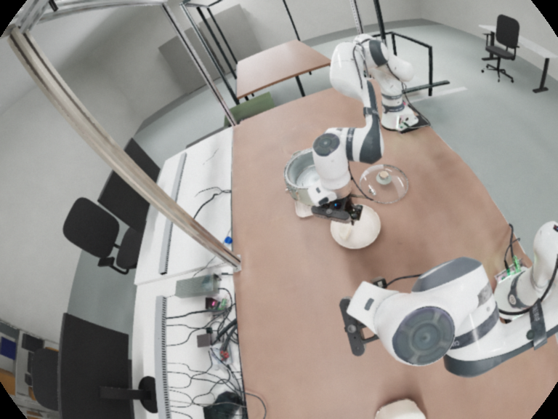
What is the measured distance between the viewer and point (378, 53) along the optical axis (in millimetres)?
574

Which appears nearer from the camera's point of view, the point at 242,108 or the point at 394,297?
the point at 394,297

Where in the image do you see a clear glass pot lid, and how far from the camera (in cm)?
(381, 184), 89.5 cm

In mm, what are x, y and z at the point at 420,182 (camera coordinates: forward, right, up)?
(863, 627, 121)

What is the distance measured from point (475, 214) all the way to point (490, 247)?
0.519 ft

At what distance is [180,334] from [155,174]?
111.9 centimetres

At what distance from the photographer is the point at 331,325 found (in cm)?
68.4

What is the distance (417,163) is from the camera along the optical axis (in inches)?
36.29

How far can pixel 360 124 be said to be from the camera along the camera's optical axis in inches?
47.69

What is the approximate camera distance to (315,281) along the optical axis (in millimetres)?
799

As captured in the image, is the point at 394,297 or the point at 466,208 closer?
the point at 394,297

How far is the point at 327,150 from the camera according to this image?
518 mm

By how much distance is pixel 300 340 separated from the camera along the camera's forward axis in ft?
2.256

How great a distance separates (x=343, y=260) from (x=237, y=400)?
0.671 m

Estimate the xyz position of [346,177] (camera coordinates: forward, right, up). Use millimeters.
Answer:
(583, 180, 85)

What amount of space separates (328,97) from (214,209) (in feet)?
3.728

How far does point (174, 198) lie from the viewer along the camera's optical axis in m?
1.407
